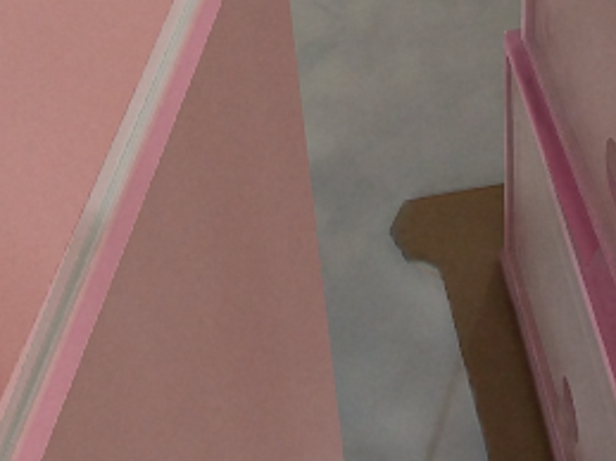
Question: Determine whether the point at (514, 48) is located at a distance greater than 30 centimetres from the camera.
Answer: yes

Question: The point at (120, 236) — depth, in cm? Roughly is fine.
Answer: approx. 24 centimetres

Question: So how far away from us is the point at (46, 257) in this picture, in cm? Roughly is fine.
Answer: approx. 43 centimetres

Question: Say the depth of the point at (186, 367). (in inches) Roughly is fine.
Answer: approx. 11 inches

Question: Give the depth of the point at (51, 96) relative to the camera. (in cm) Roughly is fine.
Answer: approx. 38 centimetres

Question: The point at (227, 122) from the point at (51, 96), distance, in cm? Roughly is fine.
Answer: approx. 10 centimetres

